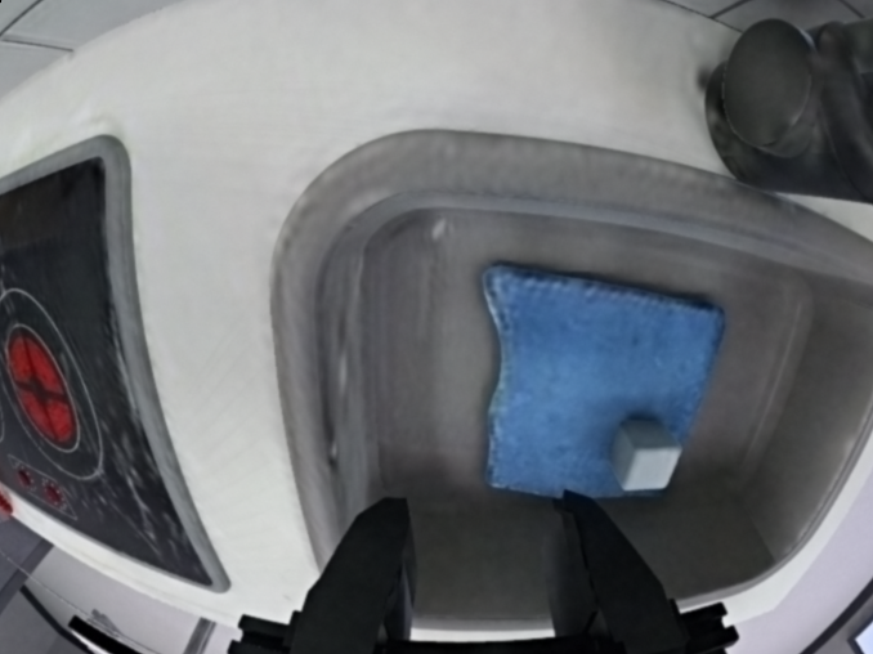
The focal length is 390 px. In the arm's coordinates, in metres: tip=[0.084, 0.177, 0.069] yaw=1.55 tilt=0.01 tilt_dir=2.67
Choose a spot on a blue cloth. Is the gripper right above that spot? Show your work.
Blue cloth: at (585, 349)
Going straight down, the gripper lands at: (472, 381)
Gap right in the image ≈ 0.047 m
Gap up in the image ≈ 0.018 m
Image right, in the arm's axes = (cos(yaw), sin(yaw)) = (cos(1.55), sin(1.55)) = (0.021, 1.000)
Image up, in the arm's axes = (-sin(yaw), cos(yaw)) = (-1.000, 0.021)
Move = gap right × image right + gap up × image up = 0.047 × (0.021, 1.000) + 0.018 × (-1.000, 0.021) = (-0.017, 0.047) m
New position = tip + move = (0.084, 0.177) + (-0.017, 0.047) = (0.067, 0.224) m
Distance to move = √((-0.017)² + 0.047²) = 0.050 m
Lined up (within 0.02 m)? 0.050 ≥ 0.02, so no
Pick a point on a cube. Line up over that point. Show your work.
Cube: at (638, 451)
Going straight down, the gripper lands at: (472, 381)
Gap right in the image ≈ 0.069 m
Gap up in the image ≈ -0.020 m
Image right, in the arm's axes = (cos(yaw), sin(yaw)) = (cos(1.55), sin(1.55)) = (0.021, 1.000)
Image up, in the arm's axes = (-sin(yaw), cos(yaw)) = (-1.000, 0.021)
Move = gap right × image right + gap up × image up = 0.069 × (0.021, 1.000) + (-0.020) × (-1.000, 0.021) = (0.021, 0.069) m
New position = tip + move = (0.084, 0.177) + (0.021, 0.069) = (0.105, 0.246) m
Distance to move = √(0.021² + 0.069²) = 0.072 m
Already lined up (within 0.02 m)? 0.072 ≥ 0.02, so no
